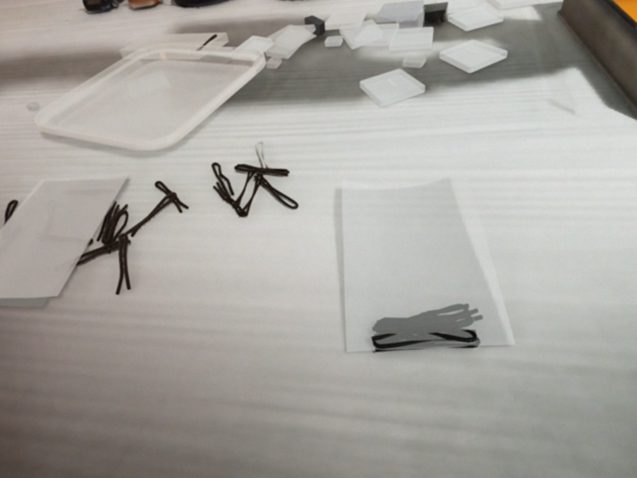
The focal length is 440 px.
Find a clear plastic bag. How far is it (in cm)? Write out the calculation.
Location: (396, 257)
Edge pixels: (344, 268), (490, 255)
Size in pixels = sqrt((490 - 344)**2 + (268 - 255)**2) = 147 px
True size ~ 6.1 cm
Depth = focal length * true size / size in pixels = 440 * 6.1 / 147 = 18.3 cm
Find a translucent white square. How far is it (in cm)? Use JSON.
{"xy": [475, 53], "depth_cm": 31.8}
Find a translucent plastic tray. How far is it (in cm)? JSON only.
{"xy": [161, 122], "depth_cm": 32.2}
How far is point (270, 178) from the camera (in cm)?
25.8
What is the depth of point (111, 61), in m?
0.43
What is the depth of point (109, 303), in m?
0.21
